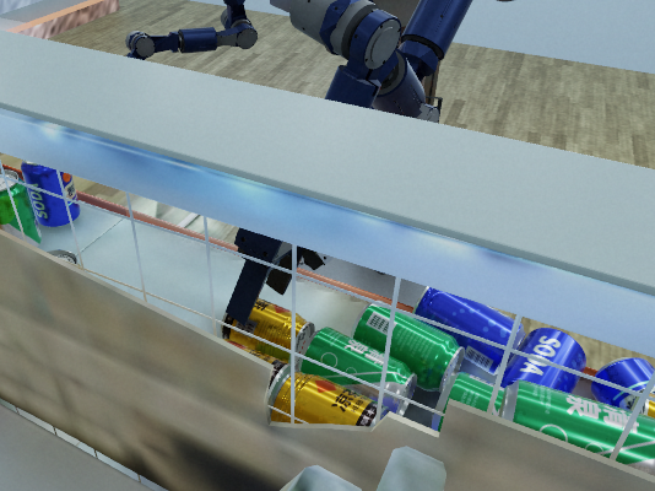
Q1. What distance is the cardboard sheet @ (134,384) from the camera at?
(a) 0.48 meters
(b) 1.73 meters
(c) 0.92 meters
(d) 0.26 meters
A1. a

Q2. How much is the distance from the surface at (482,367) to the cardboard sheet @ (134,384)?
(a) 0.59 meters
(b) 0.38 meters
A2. b

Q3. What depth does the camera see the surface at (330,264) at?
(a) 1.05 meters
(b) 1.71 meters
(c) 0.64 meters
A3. b

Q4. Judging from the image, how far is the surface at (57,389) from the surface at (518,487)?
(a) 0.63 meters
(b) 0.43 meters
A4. b

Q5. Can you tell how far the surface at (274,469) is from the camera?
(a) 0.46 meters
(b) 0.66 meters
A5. a

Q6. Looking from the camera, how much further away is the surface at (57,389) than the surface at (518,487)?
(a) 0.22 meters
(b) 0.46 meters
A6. a

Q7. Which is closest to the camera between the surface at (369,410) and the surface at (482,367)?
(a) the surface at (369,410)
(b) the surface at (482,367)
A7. a

